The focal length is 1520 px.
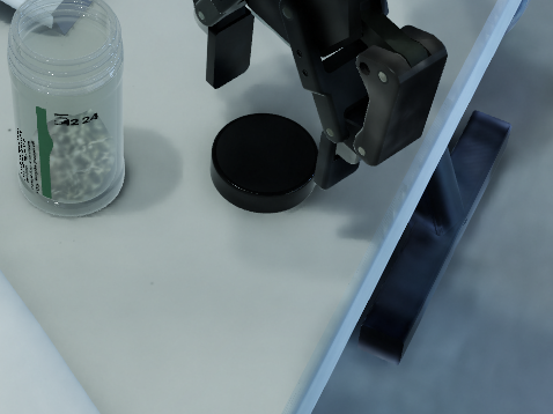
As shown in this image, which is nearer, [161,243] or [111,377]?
[111,377]

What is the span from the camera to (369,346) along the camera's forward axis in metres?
1.657

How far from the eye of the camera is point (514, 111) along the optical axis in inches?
75.02

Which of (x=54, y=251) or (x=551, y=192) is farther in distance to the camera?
(x=551, y=192)

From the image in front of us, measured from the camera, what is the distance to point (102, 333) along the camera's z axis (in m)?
0.649

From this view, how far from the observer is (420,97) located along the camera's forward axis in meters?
0.586

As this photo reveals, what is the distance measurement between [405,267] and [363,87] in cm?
107.5

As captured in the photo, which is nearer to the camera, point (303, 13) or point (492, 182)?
point (303, 13)

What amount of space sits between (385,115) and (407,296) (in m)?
1.089

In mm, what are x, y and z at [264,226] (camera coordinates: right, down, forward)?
(-5, 9, 689)

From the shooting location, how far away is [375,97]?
0.580 metres

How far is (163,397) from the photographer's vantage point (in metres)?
0.633

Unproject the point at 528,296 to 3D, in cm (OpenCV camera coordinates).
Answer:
(28.7, 10.2, 173.6)

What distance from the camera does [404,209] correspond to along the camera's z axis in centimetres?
71.8

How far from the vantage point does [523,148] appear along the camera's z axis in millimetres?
1870

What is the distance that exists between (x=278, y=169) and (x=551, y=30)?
4.494 ft

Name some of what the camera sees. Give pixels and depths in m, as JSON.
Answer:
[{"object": "small clear jar", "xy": [46, 68], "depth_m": 0.608}, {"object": "small black disc", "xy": [246, 163], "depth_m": 0.694}]

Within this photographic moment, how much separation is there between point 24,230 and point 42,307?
41mm
